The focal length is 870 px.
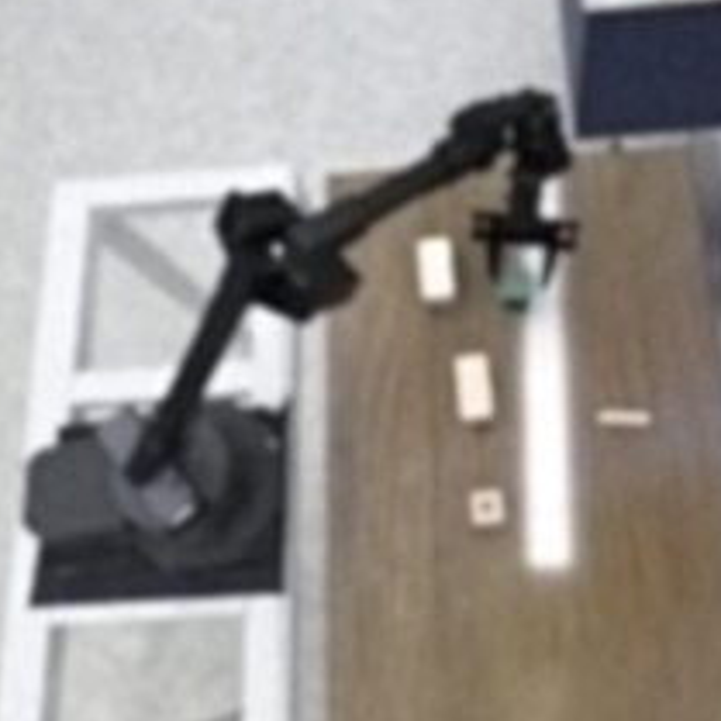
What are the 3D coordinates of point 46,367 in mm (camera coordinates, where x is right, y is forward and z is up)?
(-318, 949, -2)

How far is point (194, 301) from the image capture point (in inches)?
51.89

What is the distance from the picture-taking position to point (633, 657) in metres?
0.782

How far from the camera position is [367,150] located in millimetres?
1788

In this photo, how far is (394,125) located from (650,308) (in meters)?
1.061

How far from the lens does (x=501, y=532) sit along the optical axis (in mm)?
829

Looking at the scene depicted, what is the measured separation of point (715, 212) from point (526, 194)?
0.257 m

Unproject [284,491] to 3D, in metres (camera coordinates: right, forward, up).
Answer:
(-0.067, 0.867, -0.122)

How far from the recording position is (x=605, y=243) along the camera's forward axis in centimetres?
87.5

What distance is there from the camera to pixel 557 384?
0.851 meters

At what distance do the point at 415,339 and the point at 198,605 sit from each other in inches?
12.74

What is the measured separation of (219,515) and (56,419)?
23.5 cm

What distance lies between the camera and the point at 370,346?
2.944ft

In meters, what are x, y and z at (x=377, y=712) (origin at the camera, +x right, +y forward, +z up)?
(0.021, 0.815, -0.311)

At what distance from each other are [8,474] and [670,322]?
4.444ft

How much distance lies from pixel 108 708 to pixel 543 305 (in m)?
1.163

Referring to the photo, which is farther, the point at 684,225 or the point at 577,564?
the point at 684,225

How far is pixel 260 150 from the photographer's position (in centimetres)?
183.3

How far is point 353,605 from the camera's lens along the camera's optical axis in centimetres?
84.1
